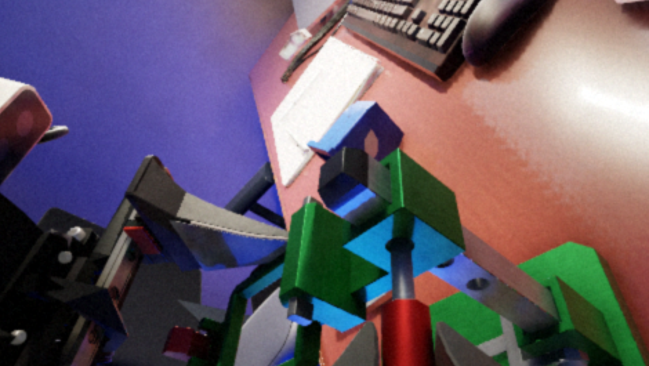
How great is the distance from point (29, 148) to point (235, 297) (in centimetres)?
10.6

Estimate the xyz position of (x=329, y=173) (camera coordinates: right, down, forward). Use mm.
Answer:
(2, -3, 116)

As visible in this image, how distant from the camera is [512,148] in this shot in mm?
309

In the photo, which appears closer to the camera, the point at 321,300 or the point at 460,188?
the point at 321,300

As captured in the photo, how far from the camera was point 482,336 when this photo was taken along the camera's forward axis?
0.23 m

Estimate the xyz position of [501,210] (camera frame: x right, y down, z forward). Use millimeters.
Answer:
(126, 19, 286)

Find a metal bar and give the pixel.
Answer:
[466,271]

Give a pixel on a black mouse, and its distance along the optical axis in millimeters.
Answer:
(506, 10), 359 millimeters

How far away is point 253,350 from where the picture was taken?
2.077 feet

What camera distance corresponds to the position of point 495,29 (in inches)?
14.20

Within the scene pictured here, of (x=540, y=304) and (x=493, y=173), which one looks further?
(x=493, y=173)

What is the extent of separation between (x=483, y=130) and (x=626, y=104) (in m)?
0.11

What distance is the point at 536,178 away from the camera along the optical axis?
0.28m

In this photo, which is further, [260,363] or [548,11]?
[260,363]

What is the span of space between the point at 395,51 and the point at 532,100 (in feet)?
0.81

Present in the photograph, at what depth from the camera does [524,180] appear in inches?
11.19

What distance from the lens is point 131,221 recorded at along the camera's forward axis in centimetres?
20.9

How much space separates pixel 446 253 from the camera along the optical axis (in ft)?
0.40

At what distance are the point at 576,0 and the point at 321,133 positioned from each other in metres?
0.36
